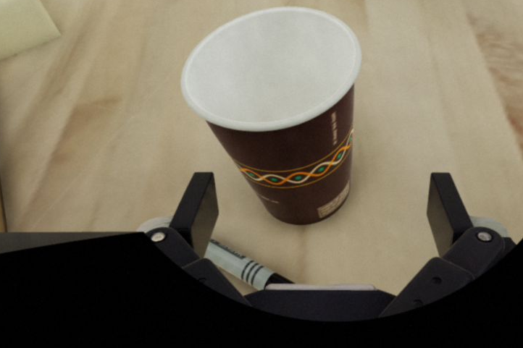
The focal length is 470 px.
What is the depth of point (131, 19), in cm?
46.8
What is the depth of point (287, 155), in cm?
22.3
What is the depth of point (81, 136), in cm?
36.5
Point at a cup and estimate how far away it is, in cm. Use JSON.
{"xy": [245, 84], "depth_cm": 27.7}
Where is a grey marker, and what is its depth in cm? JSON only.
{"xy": [243, 265], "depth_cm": 26.1}
